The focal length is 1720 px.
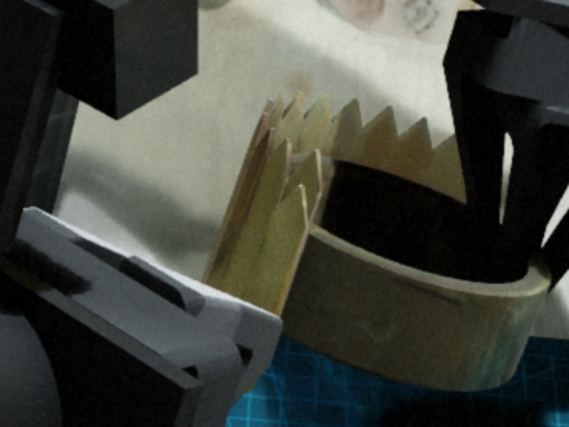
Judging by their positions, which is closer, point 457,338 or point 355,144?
point 457,338

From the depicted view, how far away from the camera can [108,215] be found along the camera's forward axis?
0.630m

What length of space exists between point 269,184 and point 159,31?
6.32 inches

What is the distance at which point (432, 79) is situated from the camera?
0.714m

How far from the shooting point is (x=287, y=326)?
472 millimetres

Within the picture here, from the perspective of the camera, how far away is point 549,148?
1.561 feet

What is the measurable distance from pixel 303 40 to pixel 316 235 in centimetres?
27.1

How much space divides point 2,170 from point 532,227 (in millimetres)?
215

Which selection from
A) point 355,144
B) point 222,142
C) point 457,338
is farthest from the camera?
point 222,142

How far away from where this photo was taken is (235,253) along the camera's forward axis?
0.485 metres

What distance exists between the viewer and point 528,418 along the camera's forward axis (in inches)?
22.53

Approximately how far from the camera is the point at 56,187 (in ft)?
2.143

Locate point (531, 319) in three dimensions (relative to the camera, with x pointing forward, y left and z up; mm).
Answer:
(490, -70, -30)

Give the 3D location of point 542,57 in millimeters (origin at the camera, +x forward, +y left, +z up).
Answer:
(465, -70, 42)

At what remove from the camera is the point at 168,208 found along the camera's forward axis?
636 mm

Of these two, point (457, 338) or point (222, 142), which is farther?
point (222, 142)

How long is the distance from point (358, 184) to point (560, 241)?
6.9cm
